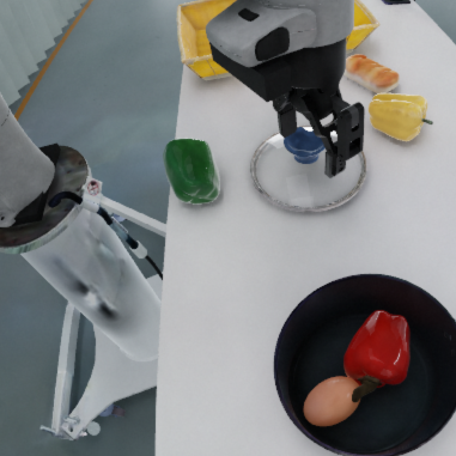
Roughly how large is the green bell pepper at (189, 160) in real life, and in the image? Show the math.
Real span ≈ 9.3 cm
Edge pixels: (185, 137), (198, 204)
Span in pixels = √((198 − 185)² + (204 − 137)²) = 68 px
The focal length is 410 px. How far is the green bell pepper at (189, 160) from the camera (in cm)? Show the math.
Depth = focal length × real span / span in pixels = 410 × 9.3 / 68 = 56.1 cm
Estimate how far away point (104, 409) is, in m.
0.99
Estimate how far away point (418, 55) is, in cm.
75.6
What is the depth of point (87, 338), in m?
1.24
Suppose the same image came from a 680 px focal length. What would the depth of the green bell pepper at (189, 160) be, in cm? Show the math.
Depth = focal length × real span / span in pixels = 680 × 9.3 / 68 = 93.0 cm
